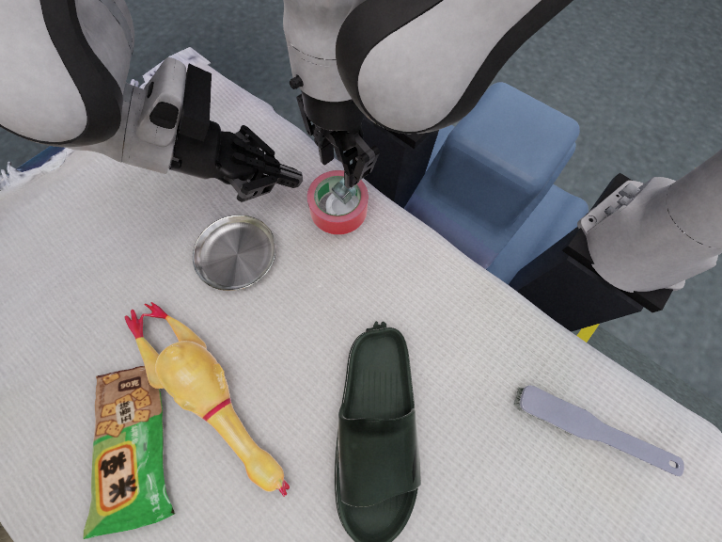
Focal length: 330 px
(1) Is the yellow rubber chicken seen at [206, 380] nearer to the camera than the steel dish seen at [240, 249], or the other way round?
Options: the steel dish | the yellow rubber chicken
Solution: the yellow rubber chicken
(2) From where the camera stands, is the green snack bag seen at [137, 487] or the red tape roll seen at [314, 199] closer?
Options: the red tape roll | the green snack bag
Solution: the green snack bag
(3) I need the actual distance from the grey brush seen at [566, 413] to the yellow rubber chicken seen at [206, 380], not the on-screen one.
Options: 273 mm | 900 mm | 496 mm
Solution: 496 mm
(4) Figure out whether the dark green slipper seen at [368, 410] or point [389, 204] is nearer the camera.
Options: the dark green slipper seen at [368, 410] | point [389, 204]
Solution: the dark green slipper seen at [368, 410]
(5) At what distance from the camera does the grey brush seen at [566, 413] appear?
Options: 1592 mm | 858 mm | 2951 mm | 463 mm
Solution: 463 mm
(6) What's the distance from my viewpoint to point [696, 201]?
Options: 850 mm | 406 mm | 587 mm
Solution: 406 mm
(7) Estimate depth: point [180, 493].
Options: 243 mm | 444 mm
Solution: 444 mm
